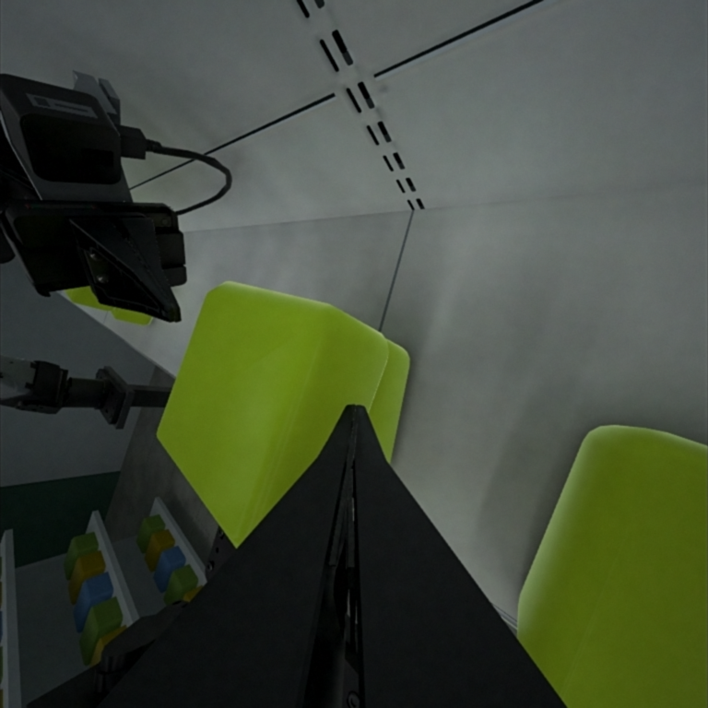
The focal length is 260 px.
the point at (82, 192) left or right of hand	Left
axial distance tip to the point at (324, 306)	0.045 m
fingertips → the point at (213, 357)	0.100 m
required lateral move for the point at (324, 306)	Left
